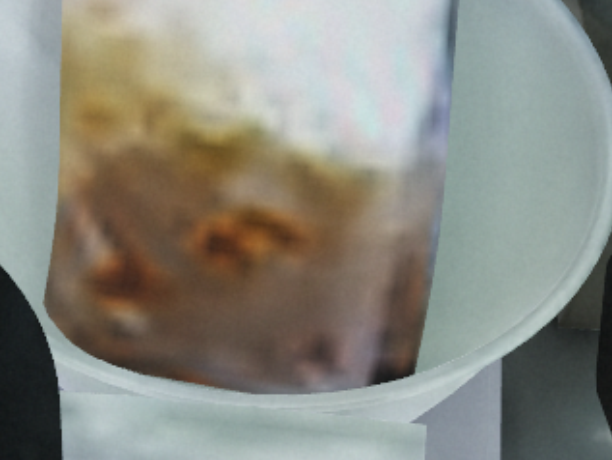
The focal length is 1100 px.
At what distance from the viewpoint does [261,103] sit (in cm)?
18.6

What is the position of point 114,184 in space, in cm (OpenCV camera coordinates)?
(-3.3, -0.8, 18.8)

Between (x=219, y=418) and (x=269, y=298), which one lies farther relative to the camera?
(x=269, y=298)

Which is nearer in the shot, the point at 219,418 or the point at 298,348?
the point at 219,418

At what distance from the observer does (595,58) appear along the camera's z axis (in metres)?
0.181

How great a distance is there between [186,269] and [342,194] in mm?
30

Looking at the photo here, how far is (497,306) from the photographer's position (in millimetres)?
189

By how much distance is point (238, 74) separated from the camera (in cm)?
18.5

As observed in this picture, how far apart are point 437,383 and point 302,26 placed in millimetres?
69

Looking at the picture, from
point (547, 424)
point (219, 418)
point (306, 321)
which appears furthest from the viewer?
point (547, 424)

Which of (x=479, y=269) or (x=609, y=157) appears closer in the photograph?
(x=609, y=157)

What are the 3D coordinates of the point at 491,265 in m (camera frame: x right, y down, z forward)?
(0.033, 0.006, 0.200)

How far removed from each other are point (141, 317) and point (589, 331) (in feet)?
0.365

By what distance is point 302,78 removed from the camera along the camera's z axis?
0.608 feet

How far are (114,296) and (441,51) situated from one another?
0.069 meters

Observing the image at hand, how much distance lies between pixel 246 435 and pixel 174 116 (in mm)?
68

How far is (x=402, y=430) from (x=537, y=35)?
84 mm

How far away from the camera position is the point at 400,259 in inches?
7.48

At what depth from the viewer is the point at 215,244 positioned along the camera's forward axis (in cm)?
18.8

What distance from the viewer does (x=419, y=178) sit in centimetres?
18.8

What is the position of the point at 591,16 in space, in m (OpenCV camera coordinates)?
(0.061, -0.045, 0.238)

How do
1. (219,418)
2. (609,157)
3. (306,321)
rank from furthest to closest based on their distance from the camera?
1. (306,321)
2. (609,157)
3. (219,418)

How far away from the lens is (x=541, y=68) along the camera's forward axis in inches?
7.54
